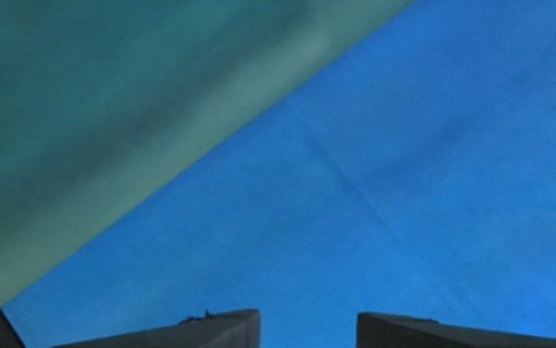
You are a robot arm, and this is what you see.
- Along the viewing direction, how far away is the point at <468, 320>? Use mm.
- That's 372 mm.
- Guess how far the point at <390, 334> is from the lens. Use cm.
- About 12.8 cm.
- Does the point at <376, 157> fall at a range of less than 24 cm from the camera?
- No.
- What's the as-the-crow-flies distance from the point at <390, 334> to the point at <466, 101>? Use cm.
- They're about 34.1 cm apart.
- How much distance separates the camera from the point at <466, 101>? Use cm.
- Looks like 43.2 cm.
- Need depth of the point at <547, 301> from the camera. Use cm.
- Somewhere near 37.6 cm.
